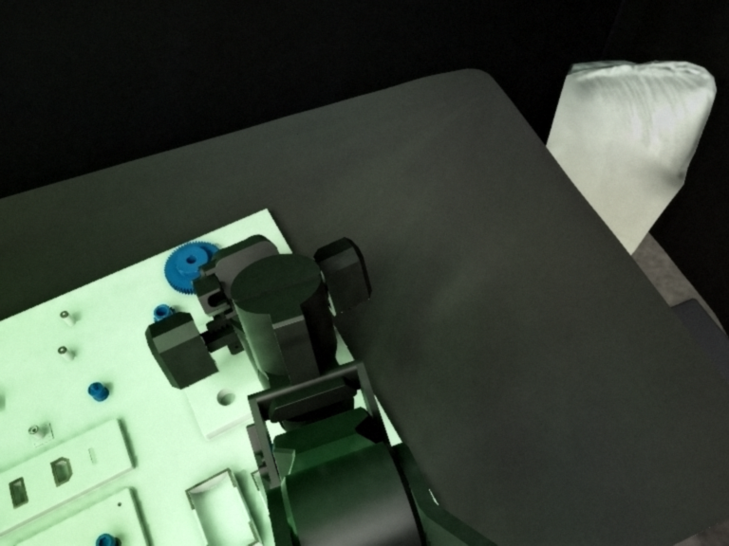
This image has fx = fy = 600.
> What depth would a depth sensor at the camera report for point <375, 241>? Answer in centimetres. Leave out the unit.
66
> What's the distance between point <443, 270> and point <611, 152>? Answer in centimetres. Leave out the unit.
99
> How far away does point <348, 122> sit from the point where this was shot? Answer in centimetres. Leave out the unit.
76
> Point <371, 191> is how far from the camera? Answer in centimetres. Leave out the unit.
70
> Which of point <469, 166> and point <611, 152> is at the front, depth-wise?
point <469, 166>
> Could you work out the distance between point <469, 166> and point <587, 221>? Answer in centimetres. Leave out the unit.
15
